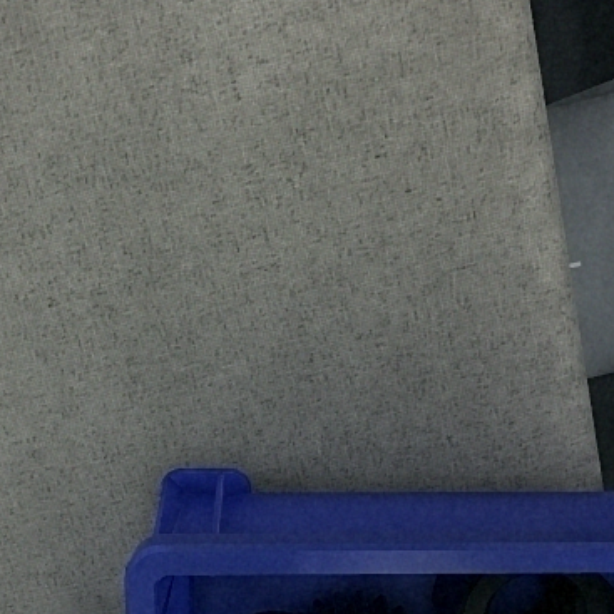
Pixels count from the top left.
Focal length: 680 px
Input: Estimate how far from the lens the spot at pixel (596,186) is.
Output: That's 93.5 cm.
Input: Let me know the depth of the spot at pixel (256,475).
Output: It's about 21.9 cm away.
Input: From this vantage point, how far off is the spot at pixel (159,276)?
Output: 20.9 cm, roughly.
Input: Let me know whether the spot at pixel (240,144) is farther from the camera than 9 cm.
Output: yes
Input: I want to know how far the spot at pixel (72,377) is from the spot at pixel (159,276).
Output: Around 4.3 cm.
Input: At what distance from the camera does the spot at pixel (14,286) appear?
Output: The depth is 20.6 cm.
